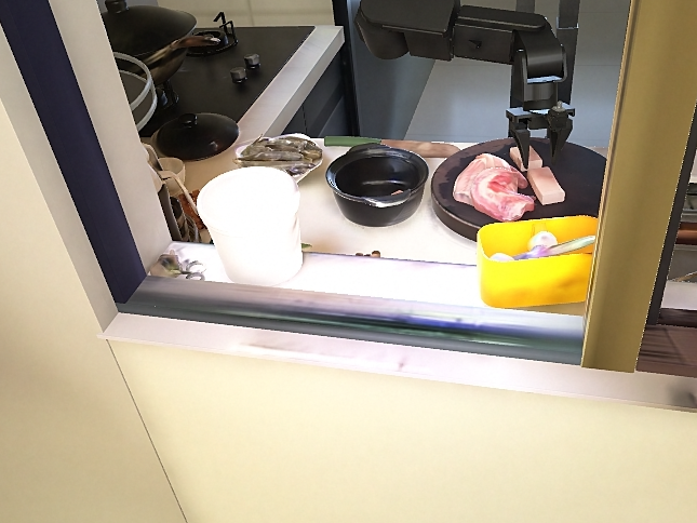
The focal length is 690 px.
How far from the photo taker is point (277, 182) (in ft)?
2.876

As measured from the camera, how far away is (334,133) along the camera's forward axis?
2162mm

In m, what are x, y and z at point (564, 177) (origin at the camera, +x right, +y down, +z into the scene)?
(0.384, -0.149, 1.230)

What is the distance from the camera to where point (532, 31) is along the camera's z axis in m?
1.158

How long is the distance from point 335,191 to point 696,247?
699 mm

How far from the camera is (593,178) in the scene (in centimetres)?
121.7

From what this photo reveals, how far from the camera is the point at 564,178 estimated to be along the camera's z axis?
48.29 inches

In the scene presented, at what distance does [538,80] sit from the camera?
115.0 cm

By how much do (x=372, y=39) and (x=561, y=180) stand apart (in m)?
0.420

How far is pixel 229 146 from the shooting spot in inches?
59.88

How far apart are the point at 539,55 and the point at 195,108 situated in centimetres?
89.9

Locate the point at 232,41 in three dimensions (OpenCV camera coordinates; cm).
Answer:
(-34.2, -65.1, 205.3)

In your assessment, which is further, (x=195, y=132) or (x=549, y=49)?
(x=195, y=132)

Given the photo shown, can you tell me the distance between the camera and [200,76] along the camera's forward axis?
1869 mm

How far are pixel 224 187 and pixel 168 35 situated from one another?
82.7 centimetres

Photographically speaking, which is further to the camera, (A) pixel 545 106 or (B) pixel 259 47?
(B) pixel 259 47

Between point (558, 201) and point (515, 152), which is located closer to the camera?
point (558, 201)
